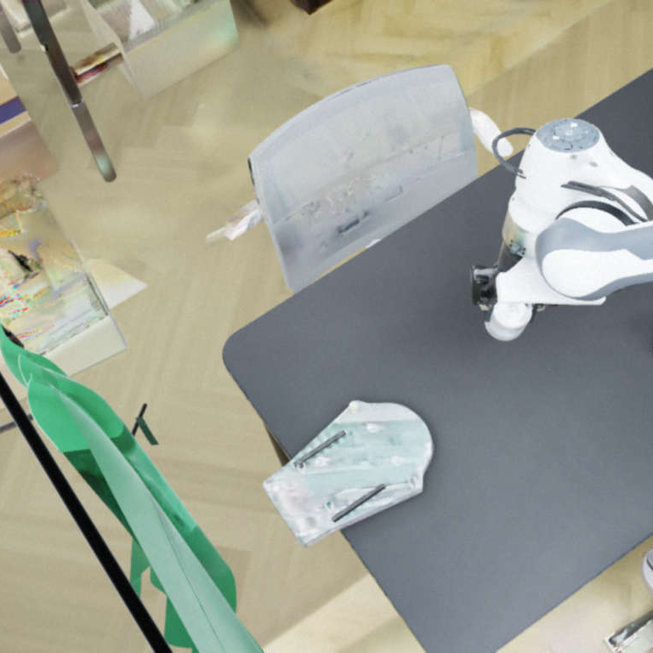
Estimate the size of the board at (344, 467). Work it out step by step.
Physical size ≈ 28.0 cm
Endpoints: (272, 503), (427, 426)
Size in pixels = √((427 − 272)² + (503 − 426)²) = 173 px
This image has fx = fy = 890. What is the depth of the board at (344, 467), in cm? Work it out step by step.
Depth = focal length × physical size ÷ size in pixels = 890 × 28.0 ÷ 173 = 144.0 cm
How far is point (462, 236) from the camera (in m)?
1.643
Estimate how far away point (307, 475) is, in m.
1.436
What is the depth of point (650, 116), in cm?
171.9
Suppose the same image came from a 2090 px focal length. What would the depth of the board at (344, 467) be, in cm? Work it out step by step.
Depth = focal length × physical size ÷ size in pixels = 2090 × 28.0 ÷ 173 = 338.3 cm
